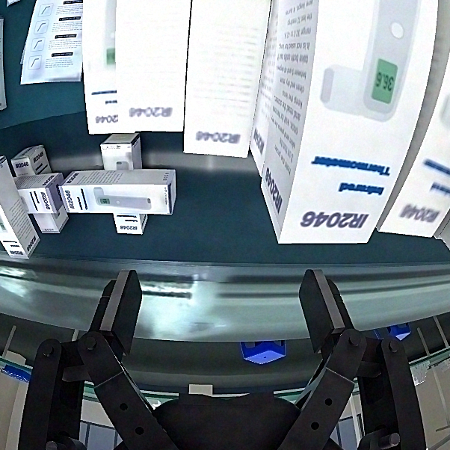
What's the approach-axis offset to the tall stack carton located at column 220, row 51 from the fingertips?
7.9 centimetres
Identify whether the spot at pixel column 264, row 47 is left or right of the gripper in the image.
right
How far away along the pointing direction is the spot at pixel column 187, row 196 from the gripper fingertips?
30.0 centimetres
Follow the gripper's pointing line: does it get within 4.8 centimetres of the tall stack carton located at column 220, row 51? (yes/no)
no
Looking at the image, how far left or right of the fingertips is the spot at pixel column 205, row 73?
0.9 centimetres to the left
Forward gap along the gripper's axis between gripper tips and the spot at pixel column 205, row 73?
8.1 centimetres
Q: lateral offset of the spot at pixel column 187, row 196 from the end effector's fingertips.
5.0 centimetres to the left
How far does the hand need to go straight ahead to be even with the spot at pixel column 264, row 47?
7.9 centimetres
